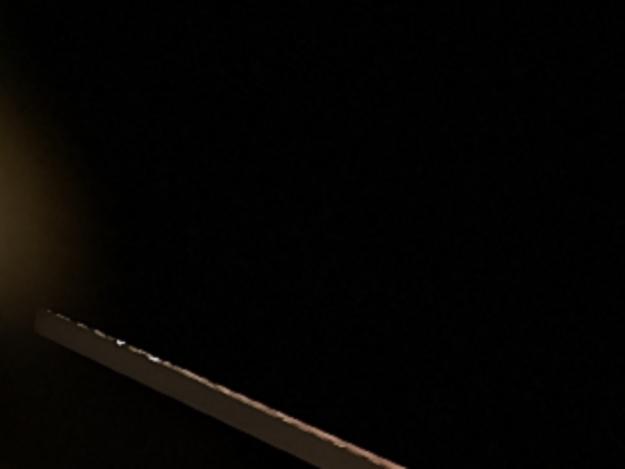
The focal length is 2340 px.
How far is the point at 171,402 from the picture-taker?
47.06 inches

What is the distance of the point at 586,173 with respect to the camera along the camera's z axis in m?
0.968

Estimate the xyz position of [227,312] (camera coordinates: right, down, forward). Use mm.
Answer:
(-42, 38, 1143)

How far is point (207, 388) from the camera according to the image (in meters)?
1.169

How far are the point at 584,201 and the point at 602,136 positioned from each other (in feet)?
0.106

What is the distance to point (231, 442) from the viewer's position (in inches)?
46.29

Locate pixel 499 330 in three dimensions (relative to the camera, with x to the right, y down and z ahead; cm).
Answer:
(8.2, 4.2, 103.0)

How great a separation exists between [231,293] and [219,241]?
0.027 meters

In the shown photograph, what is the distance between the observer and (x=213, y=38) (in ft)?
3.550

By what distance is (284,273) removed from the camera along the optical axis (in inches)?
43.56

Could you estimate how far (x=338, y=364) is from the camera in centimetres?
110.5

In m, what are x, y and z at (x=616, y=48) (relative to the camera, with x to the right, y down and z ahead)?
(0.121, -0.074, 0.936)

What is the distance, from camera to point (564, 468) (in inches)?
40.69

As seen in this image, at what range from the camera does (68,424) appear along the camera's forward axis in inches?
49.57
